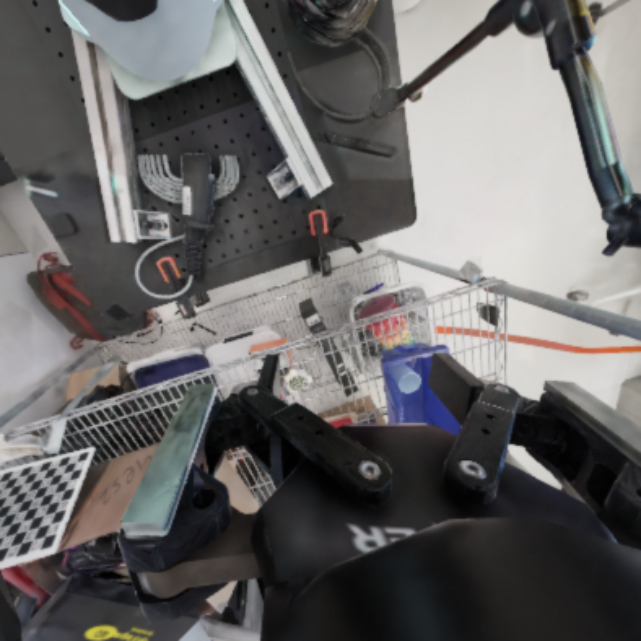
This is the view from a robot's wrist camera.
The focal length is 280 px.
Q1. If I'm looking through this camera, how far away is the checkered calibration board at x=31, y=497? Tell me briefly.
A1. Roughly 0.489 meters.

Q2. Find out if the surface at x=181, y=583 is farther than 0.1 meters from the camera
A2. no

Q3. Could you estimate how far the surface at x=205, y=226 is from the camera? Tell me briefly.
A3. About 0.417 meters from the camera.

Q4. What's the depth of the surface at x=469, y=498 in this frame? Tell me briefly.
A4. Its depth is about 0.068 meters.

Q5. For this photo, is the surface at x=233, y=340 or the surface at x=43, y=524 closer to the camera? Tell me briefly.
A5. The surface at x=43, y=524 is in front.

Q6. What distance is the surface at x=283, y=64 from the camera at? Tell me briefly.
A6. About 0.408 meters.

Q7. the depth at the surface at x=619, y=220? Tell me briefly.
A7. 0.248 meters, roughly.

